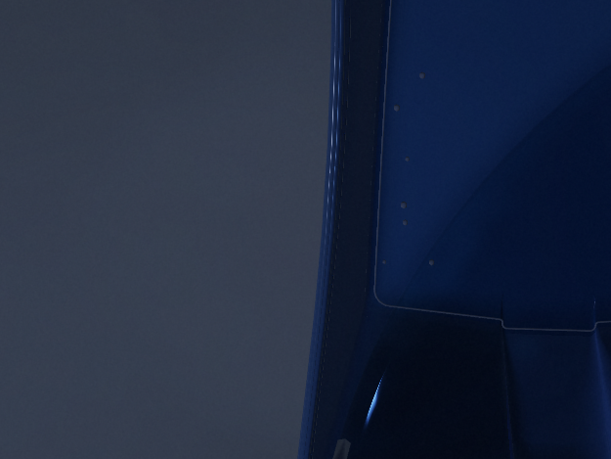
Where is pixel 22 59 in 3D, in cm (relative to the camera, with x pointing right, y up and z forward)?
(-4.6, 2.7, 23.4)

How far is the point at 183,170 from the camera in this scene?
9.45 inches

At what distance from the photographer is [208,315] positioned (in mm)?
248

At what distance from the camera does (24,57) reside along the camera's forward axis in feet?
0.766

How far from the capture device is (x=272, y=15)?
0.761ft

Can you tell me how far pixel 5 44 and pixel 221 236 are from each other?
1.86 inches

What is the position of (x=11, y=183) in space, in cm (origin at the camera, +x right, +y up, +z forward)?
(-4.9, 0.8, 24.0)

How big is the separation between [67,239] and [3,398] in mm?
32

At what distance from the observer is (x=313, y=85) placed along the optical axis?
236mm

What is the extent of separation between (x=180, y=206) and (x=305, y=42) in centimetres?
3.5

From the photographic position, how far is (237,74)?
0.235 m

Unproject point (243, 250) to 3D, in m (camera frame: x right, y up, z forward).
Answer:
(-0.010, -0.003, 0.244)

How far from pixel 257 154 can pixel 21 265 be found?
0.146 feet

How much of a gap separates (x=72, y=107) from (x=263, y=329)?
5.0cm

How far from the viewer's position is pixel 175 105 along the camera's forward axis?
0.776ft

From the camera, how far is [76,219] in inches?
9.54

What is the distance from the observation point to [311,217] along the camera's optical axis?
0.797ft
